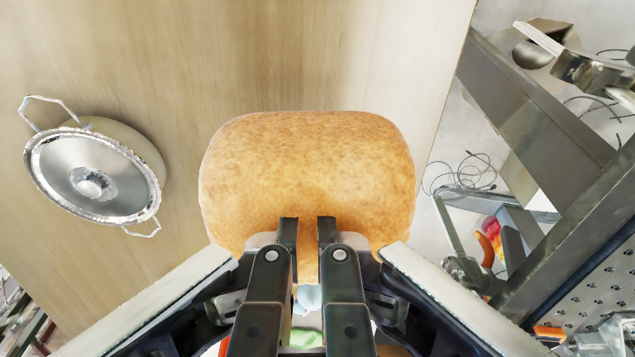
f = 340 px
Question: Please tell me the depth of the silver pot at (131, 145) as seen from the camera. (in mm) Don't use digits.
Answer: Two hundred fifty-four millimetres.

Question: Please tell me the depth of the silver cookware at (113, 183) as seen from the camera. (in mm) Don't use digits.
Answer: Two hundred sixty-two millimetres.

Question: Please tell me the depth of the surface at (14, 201) as seen from the camera. (in mm) Don't use digits.
Answer: Three hundred twenty-three millimetres.

Question: Please tell me the depth of the surface at (59, 229) as seen from the camera. (in mm) Don't use digits.
Answer: Three hundred forty-seven millimetres.

Question: Please tell me the depth of the surface at (599, 26) as seen from the camera. (in mm) Don't use digits.
Answer: Eight hundred sixty-two millimetres.

Question: Please tell me the depth of the surface at (28, 157) as seen from the camera. (in mm) Don't use digits.
Answer: Two hundred fifty millimetres.

Question: What's the distance to the surface at (73, 286) from the camera position (mm)? Don't use digits.
Answer: Four hundred fourteen millimetres.

Question: Determine whether the surface at (320, 349) or the surface at (623, 2) is closer to the camera.
Answer: The surface at (320, 349).

